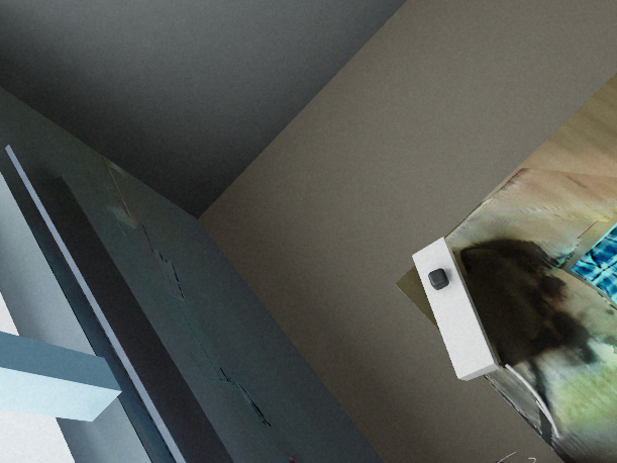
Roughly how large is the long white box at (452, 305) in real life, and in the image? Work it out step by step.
True size ≈ 20.0 cm
Edges: (428, 245), (480, 375)
Size in pixels = sqrt((480 - 428)^2 + (375 - 245)^2) = 140 px
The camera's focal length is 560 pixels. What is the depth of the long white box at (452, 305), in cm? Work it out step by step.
Distance = focal length * true size / size in pixels = 560 * 20.0 / 140 = 80.0 cm
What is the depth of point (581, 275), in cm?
74.0
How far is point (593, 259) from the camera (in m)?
0.739
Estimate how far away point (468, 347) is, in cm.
74.6
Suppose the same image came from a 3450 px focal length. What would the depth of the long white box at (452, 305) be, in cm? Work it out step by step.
Distance = focal length * true size / size in pixels = 3450 * 20.0 / 140 = 492.9 cm
